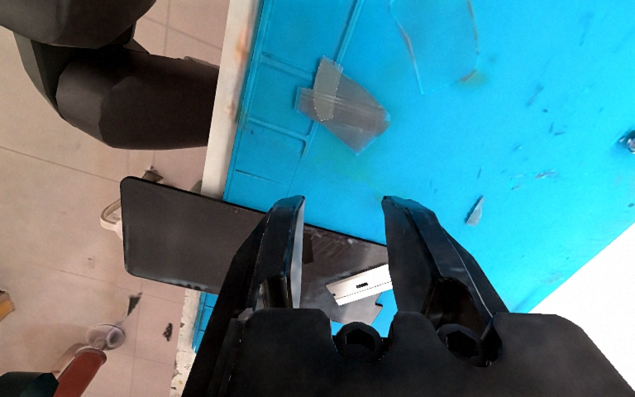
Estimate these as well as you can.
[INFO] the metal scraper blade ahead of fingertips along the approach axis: 22 millimeters
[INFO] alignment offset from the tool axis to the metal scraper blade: right by 6 millimeters, down by 76 millimeters
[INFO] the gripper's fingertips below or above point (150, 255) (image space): above
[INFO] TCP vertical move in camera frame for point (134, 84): up
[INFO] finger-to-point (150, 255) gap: 121 millimeters
